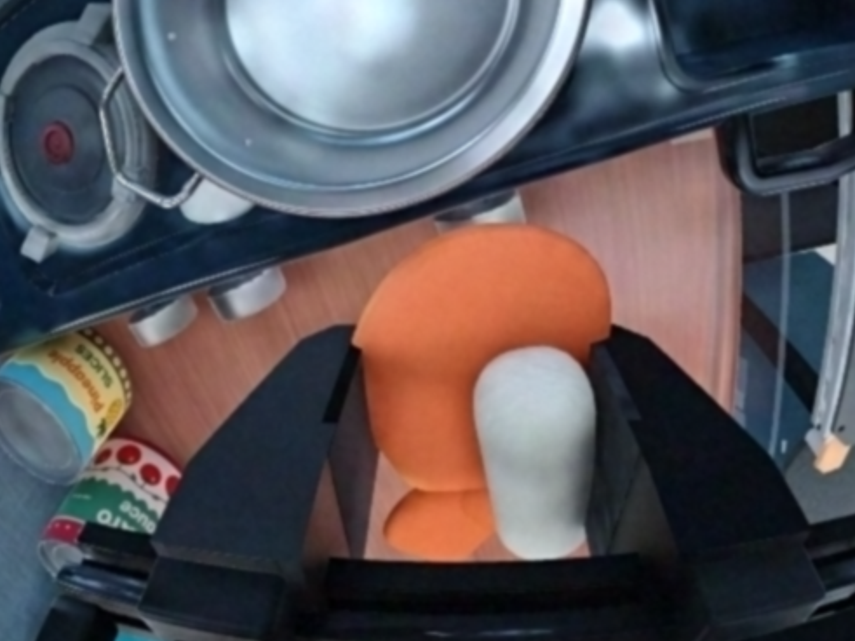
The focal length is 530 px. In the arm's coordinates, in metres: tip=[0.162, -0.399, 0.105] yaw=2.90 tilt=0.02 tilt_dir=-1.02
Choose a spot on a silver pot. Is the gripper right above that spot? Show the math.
Silver pot: at (296, 84)
Spot straight below the gripper: (470, 224)
Offset right in the picture ~ -0.045 m
Offset up in the picture ~ 0.046 m
Picture right, in the arm's axes = (cos(yaw), sin(yaw)) = (cos(2.90), sin(2.90)) = (-0.971, 0.239)
Picture up, in the arm's axes = (-sin(yaw), cos(yaw)) = (-0.239, -0.971)
Move = offset right * picture right + offset up * picture up = -0.045 * (-0.971, 0.239) + 0.046 * (-0.239, -0.971) = (0.033, -0.055) m
Target = tip + move = (0.162, -0.399) + (0.033, -0.055) = (0.195, -0.454) m
Distance to move = sqrt(0.033**2 + (-0.055)**2) = 0.064 m
Lined up (within 0.02 m)? 0.064 >= 0.02, so no
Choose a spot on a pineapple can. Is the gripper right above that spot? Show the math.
Pineapple can: at (35, 398)
Spot straight below the gripper: (470, 224)
Offset right in the picture ~ -0.184 m
Offset up in the picture ~ -0.063 m
Picture right, in the arm's axes = (cos(yaw), sin(yaw)) = (cos(2.90), sin(2.90)) = (-0.971, 0.239)
Picture up, in the arm's axes = (-sin(yaw), cos(yaw)) = (-0.239, -0.971)
Move = offset right * picture right + offset up * picture up = -0.184 * (-0.971, 0.239) + (-0.063) * (-0.239, -0.971) = (0.194, 0.017) m
Target = tip + move = (0.162, -0.399) + (0.194, 0.017) = (0.356, -0.382) m
Distance to move = sqrt(0.194**2 + 0.017**2) = 0.195 m
Lined up (within 0.02 m)? 0.195 >= 0.02, so no
